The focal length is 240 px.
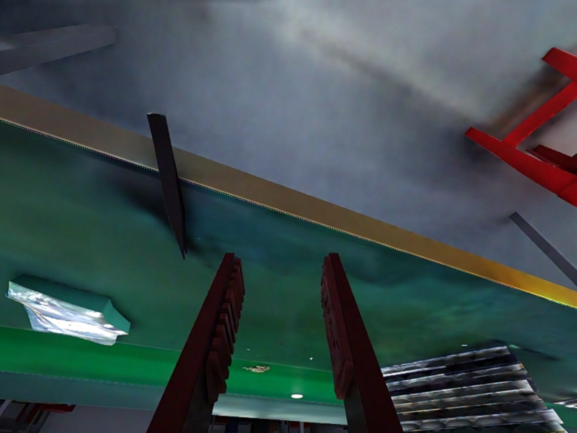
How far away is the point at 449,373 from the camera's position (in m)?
0.380

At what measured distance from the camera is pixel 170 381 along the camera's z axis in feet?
0.190

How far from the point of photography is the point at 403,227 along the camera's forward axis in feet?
4.255

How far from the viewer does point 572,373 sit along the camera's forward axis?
0.459m

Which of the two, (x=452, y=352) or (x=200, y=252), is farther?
(x=452, y=352)

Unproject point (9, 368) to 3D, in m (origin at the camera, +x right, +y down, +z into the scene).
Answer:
(-0.562, 0.307, 0.478)

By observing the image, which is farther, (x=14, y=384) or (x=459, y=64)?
(x=459, y=64)

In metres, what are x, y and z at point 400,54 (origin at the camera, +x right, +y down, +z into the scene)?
(0.360, -0.518, 0.760)

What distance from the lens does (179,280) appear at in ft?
0.796

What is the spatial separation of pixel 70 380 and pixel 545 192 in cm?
187.0

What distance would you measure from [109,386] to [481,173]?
1501 mm

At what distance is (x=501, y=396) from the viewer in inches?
13.38

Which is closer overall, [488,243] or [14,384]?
[14,384]

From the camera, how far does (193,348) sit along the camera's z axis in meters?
0.065

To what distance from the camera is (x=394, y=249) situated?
0.677 ft

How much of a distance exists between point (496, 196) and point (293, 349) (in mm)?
1298

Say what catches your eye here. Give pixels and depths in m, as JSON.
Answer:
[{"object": "plastic bag", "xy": [46, 314], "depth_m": 0.271}, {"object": "red stool", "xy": [558, 172], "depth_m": 0.665}, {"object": "thin rectangular sheet", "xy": [406, 384], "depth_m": 0.430}]

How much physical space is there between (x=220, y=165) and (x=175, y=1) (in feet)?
2.637
